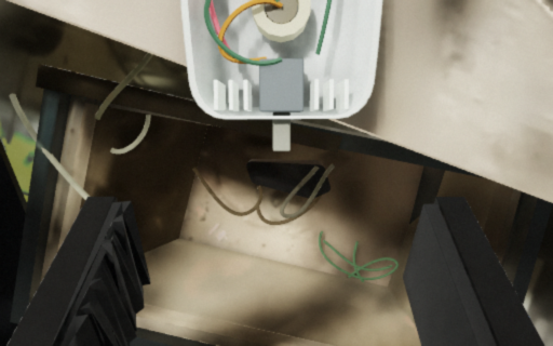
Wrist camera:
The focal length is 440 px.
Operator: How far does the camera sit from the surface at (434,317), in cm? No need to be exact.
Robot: 9 centimetres
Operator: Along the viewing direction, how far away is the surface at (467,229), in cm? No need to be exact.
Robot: 9 centimetres
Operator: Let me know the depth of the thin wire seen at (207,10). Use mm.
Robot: 111 millimetres
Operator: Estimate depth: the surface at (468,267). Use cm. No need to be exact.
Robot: 8 centimetres
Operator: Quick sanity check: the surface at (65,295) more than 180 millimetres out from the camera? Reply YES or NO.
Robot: NO
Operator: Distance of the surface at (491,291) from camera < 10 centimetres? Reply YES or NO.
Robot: YES
